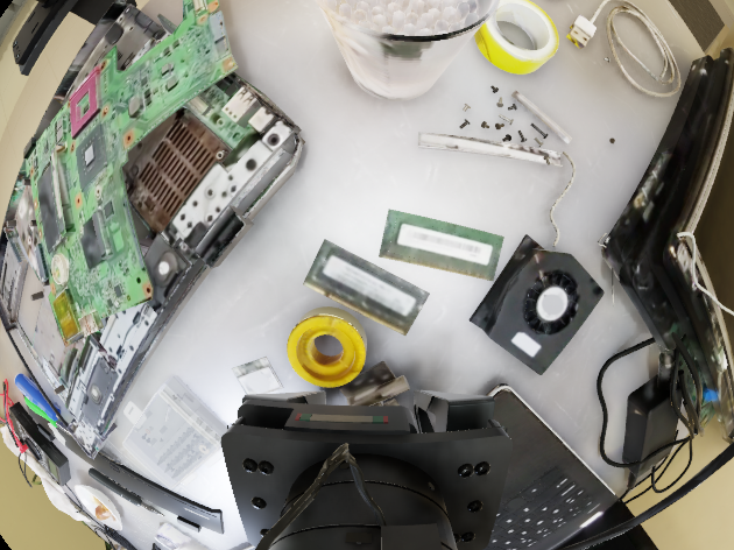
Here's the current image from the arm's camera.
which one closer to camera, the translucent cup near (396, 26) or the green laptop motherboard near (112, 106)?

the translucent cup

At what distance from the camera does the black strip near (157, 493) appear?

about 22.2 cm

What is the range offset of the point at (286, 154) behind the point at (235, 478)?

about 5.3 cm

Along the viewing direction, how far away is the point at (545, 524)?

about 19.9 cm

